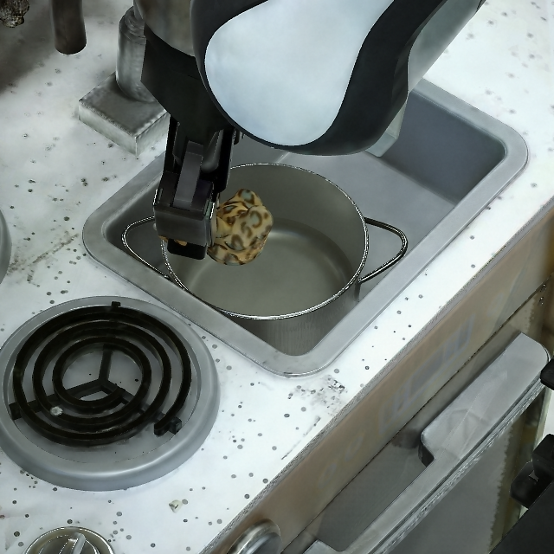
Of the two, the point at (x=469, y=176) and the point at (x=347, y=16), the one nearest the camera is the point at (x=347, y=16).
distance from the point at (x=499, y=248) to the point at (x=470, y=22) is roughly 0.20 meters
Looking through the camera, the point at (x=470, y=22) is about 1.41 meters away.
